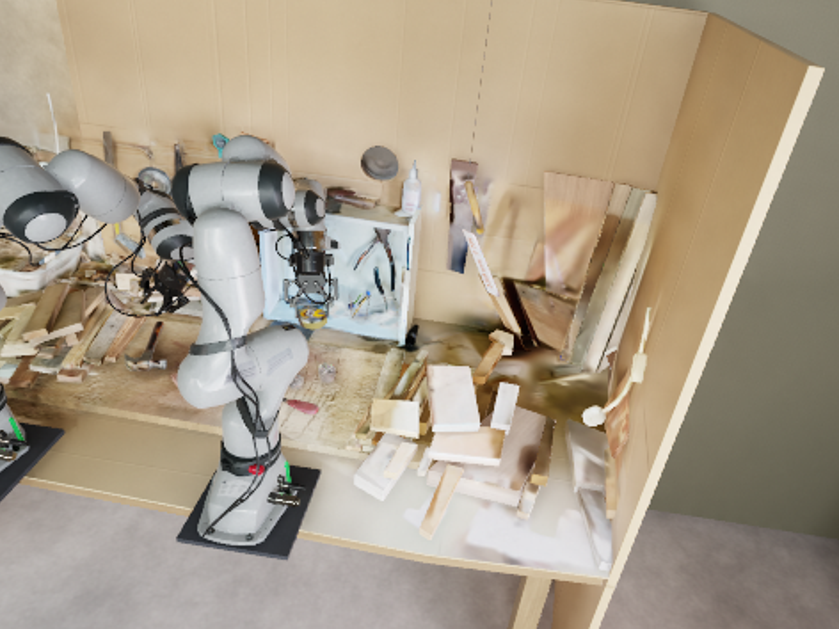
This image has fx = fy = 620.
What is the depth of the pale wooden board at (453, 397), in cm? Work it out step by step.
Actual size ≈ 12.2 cm
Opposite edges: (428, 400), (474, 395)
Size in the image = sqrt((474 - 428)^2 + (400 - 395)^2) = 46 px
Distance from the camera = focal length * actual size / size in the image = 620 * 12.2 / 46 = 164.4 cm
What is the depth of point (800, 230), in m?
1.840
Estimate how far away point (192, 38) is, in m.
1.712
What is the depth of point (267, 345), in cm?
116.9
